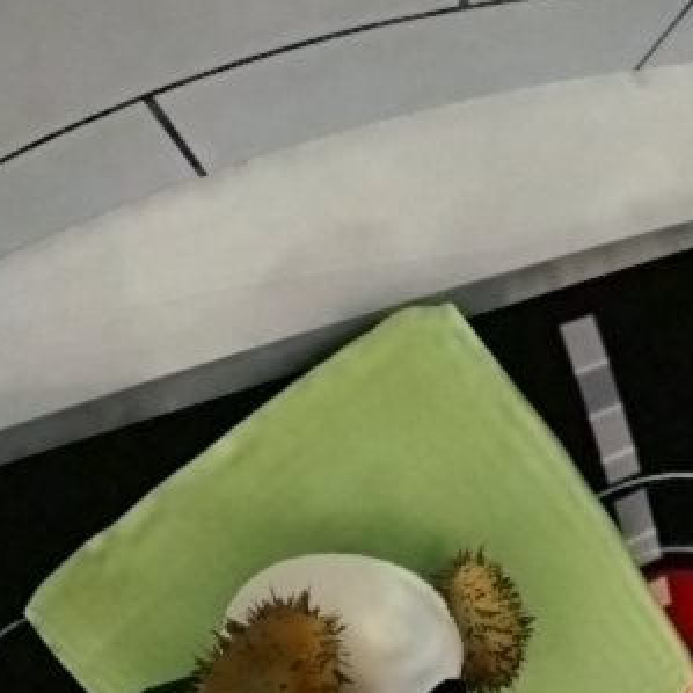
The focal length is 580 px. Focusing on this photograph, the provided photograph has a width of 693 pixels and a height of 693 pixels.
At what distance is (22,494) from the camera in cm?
10.4

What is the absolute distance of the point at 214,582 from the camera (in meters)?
0.094

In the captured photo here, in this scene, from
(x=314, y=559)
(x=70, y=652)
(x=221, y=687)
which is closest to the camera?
(x=221, y=687)

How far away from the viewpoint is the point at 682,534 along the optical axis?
3.91 inches

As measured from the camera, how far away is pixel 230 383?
0.104 meters

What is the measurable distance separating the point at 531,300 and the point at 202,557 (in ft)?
0.247

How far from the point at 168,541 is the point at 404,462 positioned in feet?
0.143

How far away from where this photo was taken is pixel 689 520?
99 mm

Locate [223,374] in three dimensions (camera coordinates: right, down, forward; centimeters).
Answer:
(-2.2, 0.5, 10.4)

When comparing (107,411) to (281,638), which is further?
(107,411)

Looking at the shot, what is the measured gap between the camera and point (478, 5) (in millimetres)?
77

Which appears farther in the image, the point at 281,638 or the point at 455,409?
the point at 455,409

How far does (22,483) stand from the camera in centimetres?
10.4

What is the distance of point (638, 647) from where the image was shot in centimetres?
8.9

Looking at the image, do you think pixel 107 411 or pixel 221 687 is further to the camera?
pixel 107 411

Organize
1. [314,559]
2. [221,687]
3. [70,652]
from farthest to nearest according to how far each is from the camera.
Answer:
[70,652]
[314,559]
[221,687]

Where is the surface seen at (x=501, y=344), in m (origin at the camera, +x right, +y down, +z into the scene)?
(0.028, 0.000, 0.103)

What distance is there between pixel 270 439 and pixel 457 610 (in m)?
0.043

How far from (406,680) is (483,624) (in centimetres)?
1.7

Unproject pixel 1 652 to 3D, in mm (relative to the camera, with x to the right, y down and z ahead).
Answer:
(-78, 68, 102)

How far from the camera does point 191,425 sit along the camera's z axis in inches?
4.10

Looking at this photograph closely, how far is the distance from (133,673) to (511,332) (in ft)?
0.316
